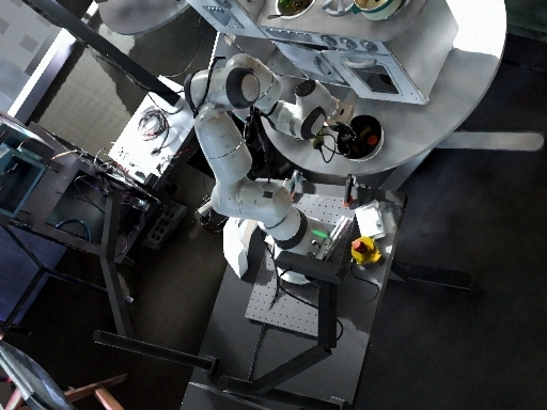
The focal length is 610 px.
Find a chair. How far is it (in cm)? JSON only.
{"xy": [45, 392], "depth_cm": 241.3}
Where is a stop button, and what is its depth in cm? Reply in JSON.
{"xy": [373, 257], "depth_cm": 180.6}
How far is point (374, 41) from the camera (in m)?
1.743
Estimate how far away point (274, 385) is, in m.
1.398
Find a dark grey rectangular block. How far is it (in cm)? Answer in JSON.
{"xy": [161, 229], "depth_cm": 360.6}
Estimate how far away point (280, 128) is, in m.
1.934
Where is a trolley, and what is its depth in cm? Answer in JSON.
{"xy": [26, 187], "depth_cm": 293.8}
